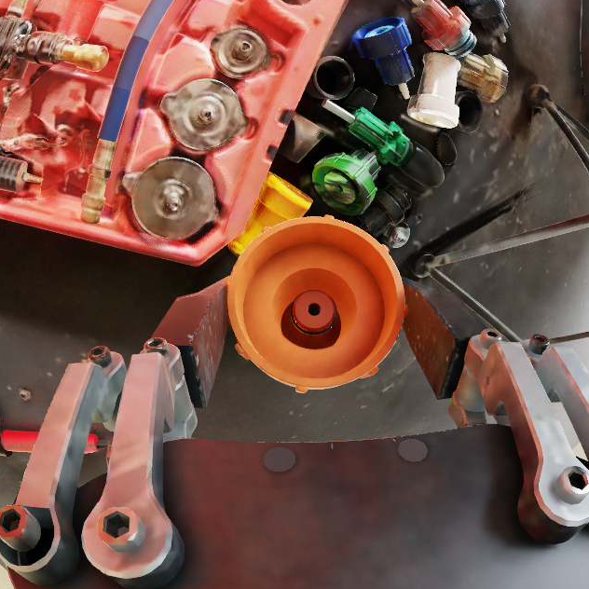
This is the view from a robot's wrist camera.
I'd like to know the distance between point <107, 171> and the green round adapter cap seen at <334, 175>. Somewhere around 18.5 cm.
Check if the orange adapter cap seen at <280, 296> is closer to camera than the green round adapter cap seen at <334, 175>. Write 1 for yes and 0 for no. 1
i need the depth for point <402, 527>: About 3.2 cm from the camera.
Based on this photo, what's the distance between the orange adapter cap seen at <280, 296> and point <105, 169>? I'd say 15.4 cm.
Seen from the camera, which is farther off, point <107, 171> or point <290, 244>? Point <107, 171> is the farther one.
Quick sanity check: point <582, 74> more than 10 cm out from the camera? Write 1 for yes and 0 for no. 1
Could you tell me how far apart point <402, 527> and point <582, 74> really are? About 59.9 cm apart.
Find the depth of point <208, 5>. Estimated at 17.1 cm.
